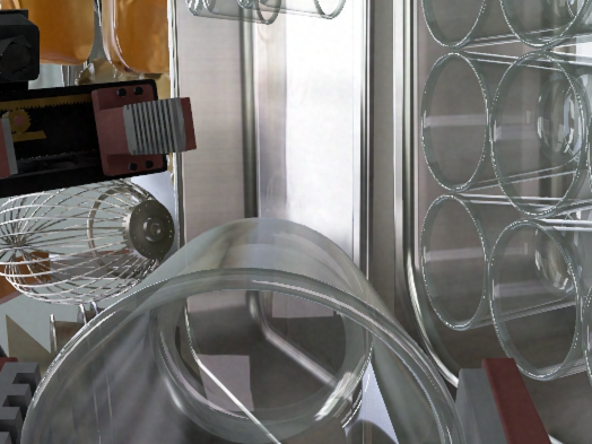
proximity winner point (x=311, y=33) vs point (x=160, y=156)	point (x=160, y=156)
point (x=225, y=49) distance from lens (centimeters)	68.7
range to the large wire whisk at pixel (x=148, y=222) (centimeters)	114.2
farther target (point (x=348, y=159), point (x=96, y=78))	point (x=96, y=78)
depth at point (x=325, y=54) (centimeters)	56.7
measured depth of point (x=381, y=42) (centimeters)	41.3
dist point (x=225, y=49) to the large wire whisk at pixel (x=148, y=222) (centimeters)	49.5
